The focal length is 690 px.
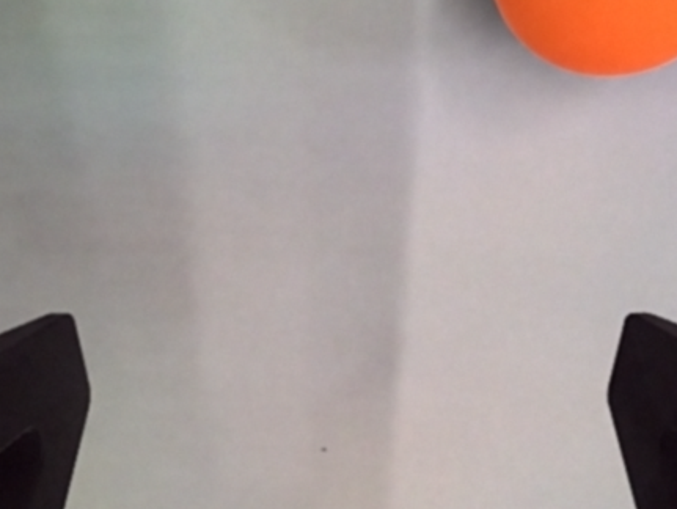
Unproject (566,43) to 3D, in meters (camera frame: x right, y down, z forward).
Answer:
(0.035, -0.032, 0.105)

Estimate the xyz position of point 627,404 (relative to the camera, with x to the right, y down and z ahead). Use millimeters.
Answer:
(36, 19, 86)

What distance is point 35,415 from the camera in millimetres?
76

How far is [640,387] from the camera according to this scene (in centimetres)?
8.2

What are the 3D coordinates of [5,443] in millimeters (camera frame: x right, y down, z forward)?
(-33, 19, 69)

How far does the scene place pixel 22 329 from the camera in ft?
0.253

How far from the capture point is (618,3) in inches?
3.81

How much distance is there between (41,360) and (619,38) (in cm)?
8.9

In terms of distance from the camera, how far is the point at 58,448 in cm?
8.2

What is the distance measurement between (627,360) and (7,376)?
7.1cm

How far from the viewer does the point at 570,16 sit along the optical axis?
0.101m

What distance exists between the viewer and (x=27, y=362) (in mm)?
74

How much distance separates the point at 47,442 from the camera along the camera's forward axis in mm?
79

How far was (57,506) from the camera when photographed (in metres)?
0.082

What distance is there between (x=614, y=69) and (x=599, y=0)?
0.015 m
